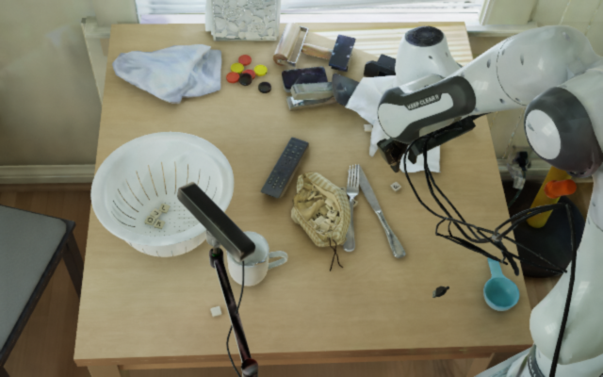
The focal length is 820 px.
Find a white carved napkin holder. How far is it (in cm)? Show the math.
Position in the image: (253, 32)
Edges: (212, 20), (276, 20)
Size in the image = 276 - 212 = 64 px
Actual size: about 15.7 cm
Depth = focal length * actual size / size in the image = 820 * 15.7 / 64 = 201.2 cm
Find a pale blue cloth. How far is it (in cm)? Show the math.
Position in the image: (203, 69)
Edges: (118, 77), (220, 72)
Size in the image = sqrt((220 - 118)^2 + (77 - 72)^2) = 102 px
Actual size: about 24.0 cm
Depth = focal length * actual size / size in the image = 820 * 24.0 / 102 = 192.9 cm
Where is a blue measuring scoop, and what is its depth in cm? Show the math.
Position in the image: (504, 297)
Edges: (483, 294), (505, 278)
Size in the image = sqrt((505 - 483)^2 + (294 - 278)^2) = 27 px
Actual size: about 5.6 cm
Depth = focal length * actual size / size in the image = 820 * 5.6 / 27 = 170.1 cm
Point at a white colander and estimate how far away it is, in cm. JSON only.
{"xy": [220, 191], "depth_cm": 165.4}
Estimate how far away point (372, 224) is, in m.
1.754
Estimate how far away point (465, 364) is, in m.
2.396
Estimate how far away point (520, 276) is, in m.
1.697
